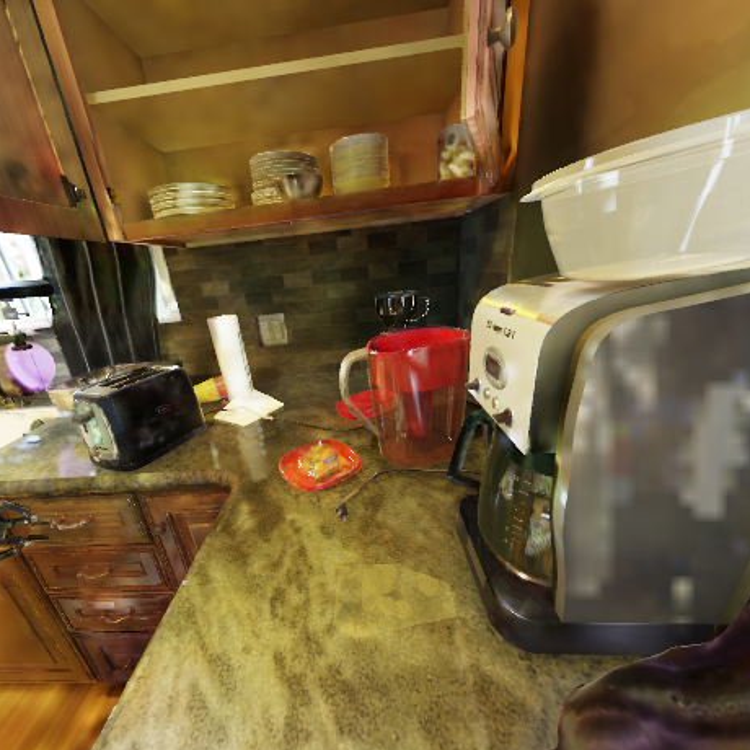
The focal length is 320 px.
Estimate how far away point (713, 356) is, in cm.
21.3
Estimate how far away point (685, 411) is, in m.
0.23
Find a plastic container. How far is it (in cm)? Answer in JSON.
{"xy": [670, 175], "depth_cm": 19.8}
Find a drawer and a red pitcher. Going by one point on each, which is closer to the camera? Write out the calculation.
Drawer: pixel (57, 569), depth ≈ 86.5 cm
Red pitcher: pixel (406, 408), depth ≈ 57.9 cm
Compare the depths: 57.9 < 86.5
Answer: red pitcher
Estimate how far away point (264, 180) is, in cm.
83.5
